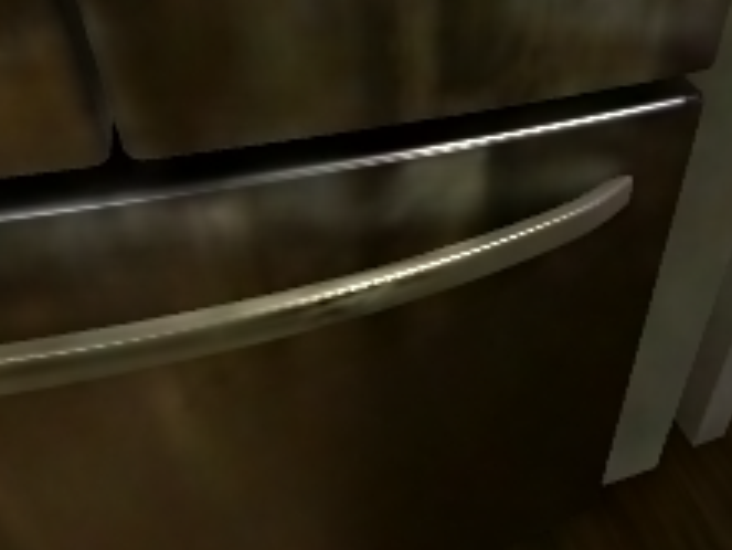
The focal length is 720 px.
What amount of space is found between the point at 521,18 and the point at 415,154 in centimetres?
11.0

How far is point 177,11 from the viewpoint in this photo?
374 millimetres

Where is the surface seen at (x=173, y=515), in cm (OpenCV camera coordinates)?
(-14.6, 19.4, 65.8)

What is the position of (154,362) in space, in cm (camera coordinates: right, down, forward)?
(-11.4, 4.8, 45.4)

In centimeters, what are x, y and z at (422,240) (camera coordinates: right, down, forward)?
(4.4, -2.6, 51.5)

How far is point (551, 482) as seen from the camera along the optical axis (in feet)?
2.696

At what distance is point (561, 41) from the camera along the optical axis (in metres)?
0.432

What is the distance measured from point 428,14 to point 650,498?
834 millimetres

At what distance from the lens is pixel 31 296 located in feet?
1.566

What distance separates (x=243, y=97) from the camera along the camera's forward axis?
41.2 centimetres

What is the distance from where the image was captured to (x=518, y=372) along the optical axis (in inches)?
25.88

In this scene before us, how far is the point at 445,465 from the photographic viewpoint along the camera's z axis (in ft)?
2.368

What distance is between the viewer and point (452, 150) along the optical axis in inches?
18.49

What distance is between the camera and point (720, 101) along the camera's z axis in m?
0.576
